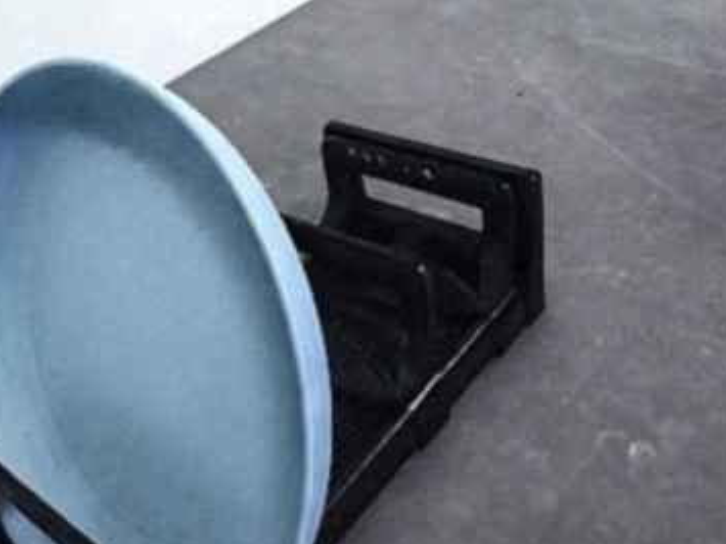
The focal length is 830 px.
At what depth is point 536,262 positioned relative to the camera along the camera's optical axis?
0.378 meters

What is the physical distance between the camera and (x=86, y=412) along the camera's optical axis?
0.309 metres

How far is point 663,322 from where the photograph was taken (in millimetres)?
386

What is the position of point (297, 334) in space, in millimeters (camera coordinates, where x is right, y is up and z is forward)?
(-16, -15, 202)

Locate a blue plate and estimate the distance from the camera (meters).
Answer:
(166,354), 0.274 meters

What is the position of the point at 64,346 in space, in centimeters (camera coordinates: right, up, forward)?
(-11.4, -2.8, 31.2)

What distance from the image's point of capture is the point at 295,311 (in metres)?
0.203

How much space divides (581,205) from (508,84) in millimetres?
157

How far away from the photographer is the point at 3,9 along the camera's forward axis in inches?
21.88

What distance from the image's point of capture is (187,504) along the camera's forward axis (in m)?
0.280

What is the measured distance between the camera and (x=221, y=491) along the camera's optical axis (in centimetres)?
26.8

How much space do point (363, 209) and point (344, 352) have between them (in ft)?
0.315

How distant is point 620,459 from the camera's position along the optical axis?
332 mm
